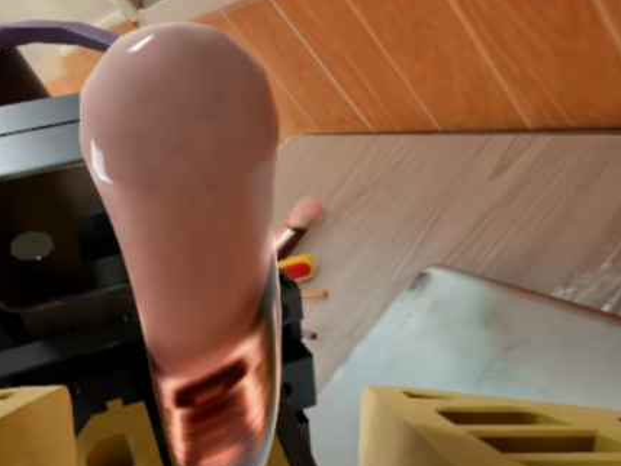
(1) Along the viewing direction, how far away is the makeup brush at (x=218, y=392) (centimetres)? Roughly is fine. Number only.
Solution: 6
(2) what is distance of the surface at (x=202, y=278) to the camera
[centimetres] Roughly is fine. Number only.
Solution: 5
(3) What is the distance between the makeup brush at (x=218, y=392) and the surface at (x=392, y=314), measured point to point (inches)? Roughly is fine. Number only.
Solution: 11
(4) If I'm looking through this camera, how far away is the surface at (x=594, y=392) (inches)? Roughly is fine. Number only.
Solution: 10
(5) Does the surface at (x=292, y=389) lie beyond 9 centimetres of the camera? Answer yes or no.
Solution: Yes
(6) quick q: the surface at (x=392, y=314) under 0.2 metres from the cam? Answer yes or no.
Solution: No
